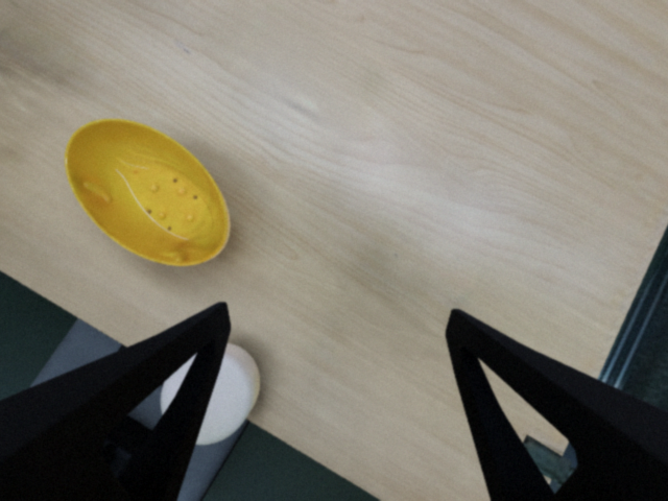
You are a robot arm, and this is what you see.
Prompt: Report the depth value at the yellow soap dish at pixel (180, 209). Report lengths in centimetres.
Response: The camera is 22.8 centimetres from the yellow soap dish at pixel (180, 209).

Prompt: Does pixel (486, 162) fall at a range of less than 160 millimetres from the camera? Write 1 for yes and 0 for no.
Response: 0

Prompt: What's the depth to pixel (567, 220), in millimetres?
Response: About 258 millimetres from the camera.

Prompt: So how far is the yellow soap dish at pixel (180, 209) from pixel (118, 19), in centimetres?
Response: Straight line: 19.8 centimetres.

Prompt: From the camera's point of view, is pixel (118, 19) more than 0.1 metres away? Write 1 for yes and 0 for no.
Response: 1

